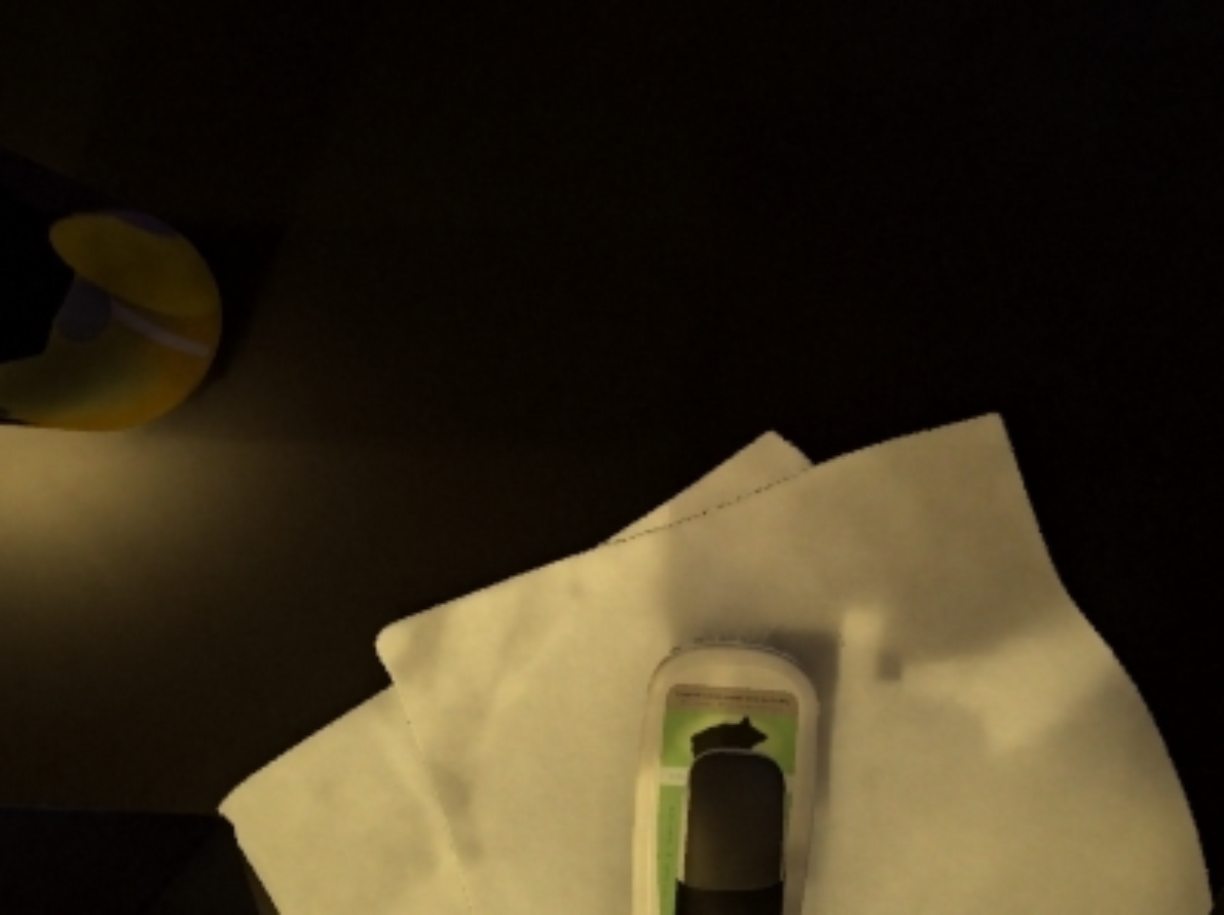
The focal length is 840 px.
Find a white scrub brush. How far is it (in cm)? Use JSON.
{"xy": [750, 817], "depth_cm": 14.7}
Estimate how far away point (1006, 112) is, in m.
0.226
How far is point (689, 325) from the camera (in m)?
0.220
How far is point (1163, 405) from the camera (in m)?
0.222
